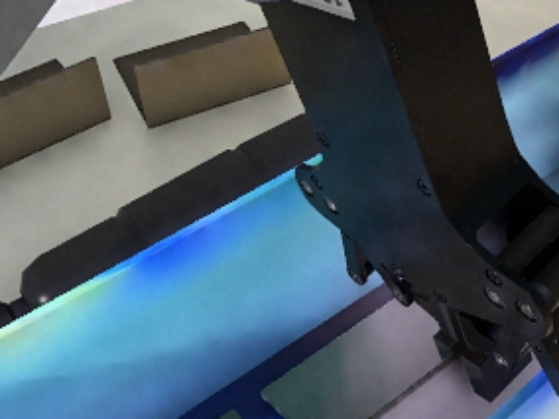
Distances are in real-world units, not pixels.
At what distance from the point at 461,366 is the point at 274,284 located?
0.291 feet

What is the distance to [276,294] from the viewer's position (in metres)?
0.321

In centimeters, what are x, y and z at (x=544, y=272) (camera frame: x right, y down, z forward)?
(5.8, 1.4, 19.0)

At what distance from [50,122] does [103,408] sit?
0.601 ft

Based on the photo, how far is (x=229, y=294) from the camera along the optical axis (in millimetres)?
306

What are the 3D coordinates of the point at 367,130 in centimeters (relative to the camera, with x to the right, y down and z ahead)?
(1.9, -1.7, 19.3)

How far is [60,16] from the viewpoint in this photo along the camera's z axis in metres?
1.960

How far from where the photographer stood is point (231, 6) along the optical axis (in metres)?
0.524

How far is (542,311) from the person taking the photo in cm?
18.4

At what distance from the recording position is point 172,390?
0.313 m

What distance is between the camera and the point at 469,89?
182mm

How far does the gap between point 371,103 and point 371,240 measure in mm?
61

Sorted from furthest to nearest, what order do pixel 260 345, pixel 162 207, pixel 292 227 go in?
pixel 162 207
pixel 260 345
pixel 292 227

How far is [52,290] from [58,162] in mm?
109

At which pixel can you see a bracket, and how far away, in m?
(215, 77), 0.442 m

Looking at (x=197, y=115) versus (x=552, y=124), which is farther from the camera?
(x=197, y=115)

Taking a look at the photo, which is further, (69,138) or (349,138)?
(69,138)

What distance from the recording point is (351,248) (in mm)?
262
